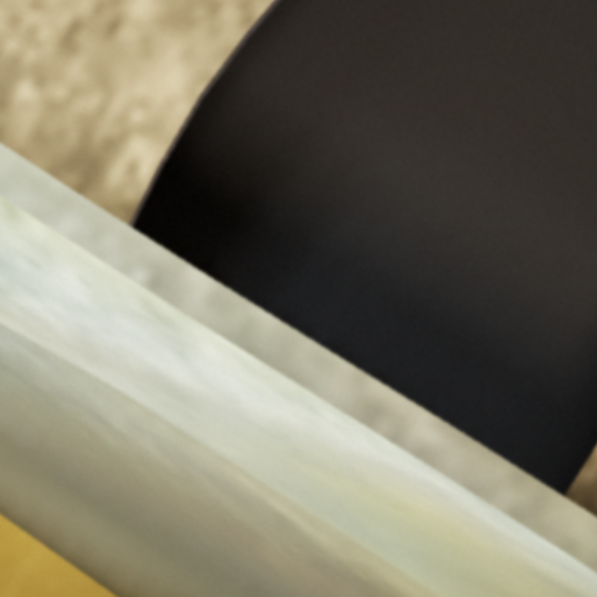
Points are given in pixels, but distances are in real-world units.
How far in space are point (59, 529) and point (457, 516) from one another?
19.3 centimetres

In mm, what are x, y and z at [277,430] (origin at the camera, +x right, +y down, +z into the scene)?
(-3, 17, 345)

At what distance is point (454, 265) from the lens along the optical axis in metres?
0.451

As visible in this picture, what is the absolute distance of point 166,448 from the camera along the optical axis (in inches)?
16.00

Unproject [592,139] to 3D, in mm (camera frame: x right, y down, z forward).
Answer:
(49, -27, 458)

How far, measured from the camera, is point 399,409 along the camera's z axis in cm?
31.6

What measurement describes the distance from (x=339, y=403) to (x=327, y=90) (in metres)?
0.150

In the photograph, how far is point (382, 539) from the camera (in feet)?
1.232

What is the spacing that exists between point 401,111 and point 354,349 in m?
0.042

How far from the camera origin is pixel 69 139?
400mm

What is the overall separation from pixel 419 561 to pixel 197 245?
0.309 ft

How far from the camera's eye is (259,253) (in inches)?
17.72

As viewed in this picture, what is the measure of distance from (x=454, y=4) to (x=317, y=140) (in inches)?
1.35

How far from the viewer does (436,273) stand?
1.477ft

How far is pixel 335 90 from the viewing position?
1.506 ft

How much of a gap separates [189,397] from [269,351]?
0.034m

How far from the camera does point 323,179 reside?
0.454 m

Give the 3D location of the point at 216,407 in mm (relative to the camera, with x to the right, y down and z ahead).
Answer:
(-10, 14, 349)
